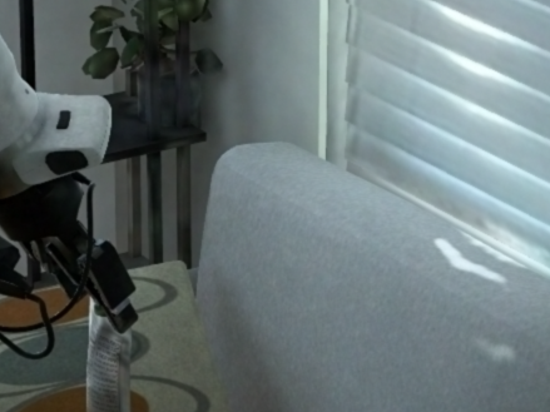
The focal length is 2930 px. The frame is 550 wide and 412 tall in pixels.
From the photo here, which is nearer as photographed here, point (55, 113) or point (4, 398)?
point (55, 113)

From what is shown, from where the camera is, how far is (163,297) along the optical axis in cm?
384.6

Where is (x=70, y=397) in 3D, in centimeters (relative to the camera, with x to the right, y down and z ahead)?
(-26.0, 24.4, 372.0)

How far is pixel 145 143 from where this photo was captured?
4289mm

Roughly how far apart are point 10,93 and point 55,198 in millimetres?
108

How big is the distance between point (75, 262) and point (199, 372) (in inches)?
55.90

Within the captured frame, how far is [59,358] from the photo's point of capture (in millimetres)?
3747

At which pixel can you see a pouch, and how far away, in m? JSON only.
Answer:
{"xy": [107, 387], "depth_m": 2.457}

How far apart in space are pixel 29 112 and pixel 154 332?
153.0 centimetres

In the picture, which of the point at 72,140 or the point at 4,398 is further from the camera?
the point at 4,398

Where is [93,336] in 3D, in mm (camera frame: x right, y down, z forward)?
(-153, 110, 2463)

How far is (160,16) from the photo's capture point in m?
4.268

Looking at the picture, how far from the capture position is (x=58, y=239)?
7.718ft

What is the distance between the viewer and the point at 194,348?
3.801 metres

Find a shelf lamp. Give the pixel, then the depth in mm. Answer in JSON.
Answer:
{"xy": [138, 143], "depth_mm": 4289}

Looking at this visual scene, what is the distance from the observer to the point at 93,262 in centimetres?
233.3

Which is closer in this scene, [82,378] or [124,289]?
[124,289]

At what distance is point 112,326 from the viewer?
2.442 m

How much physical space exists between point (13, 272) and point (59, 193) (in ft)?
0.340
